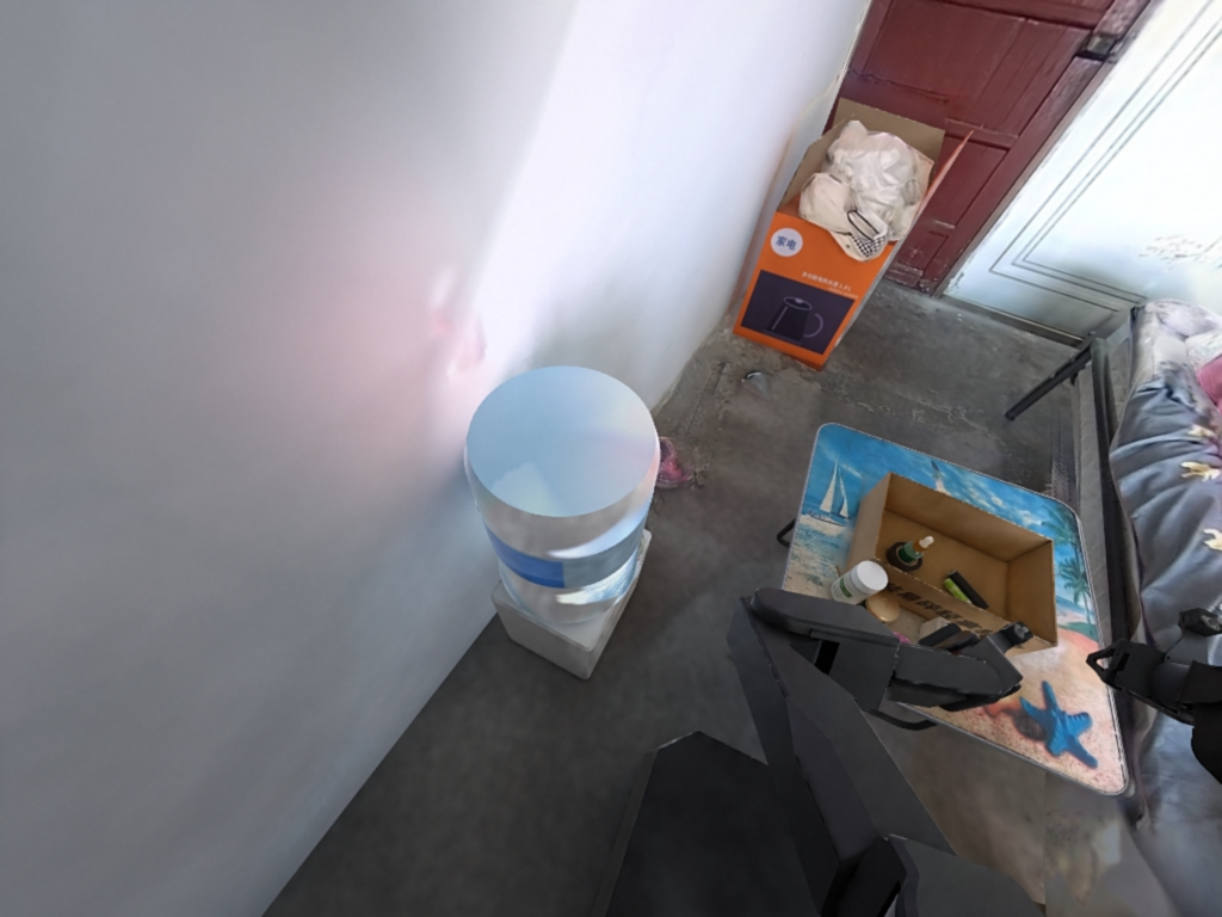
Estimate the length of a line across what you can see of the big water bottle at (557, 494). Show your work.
Real span ≈ 25.1 cm
Opposite edges: (482, 520), (659, 461)
Span in the image = √((659 - 482)² + (520 - 461)²) = 187 px
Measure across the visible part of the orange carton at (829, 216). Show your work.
Real span ≈ 42.7 cm
Opposite edges: (786, 189), (893, 256)
Span in the image = √((893 - 786)² + (256 - 189)²) = 126 px
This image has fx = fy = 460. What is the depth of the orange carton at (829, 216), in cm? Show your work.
Depth = focal length × real span / span in the image = 460 × 42.7 / 126 = 155.9 cm
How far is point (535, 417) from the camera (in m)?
0.620
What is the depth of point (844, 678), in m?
0.534
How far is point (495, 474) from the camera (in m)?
0.569
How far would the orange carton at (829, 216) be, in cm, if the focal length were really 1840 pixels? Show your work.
Depth = focal length × real span / span in the image = 1840 × 42.7 / 126 = 623.6 cm
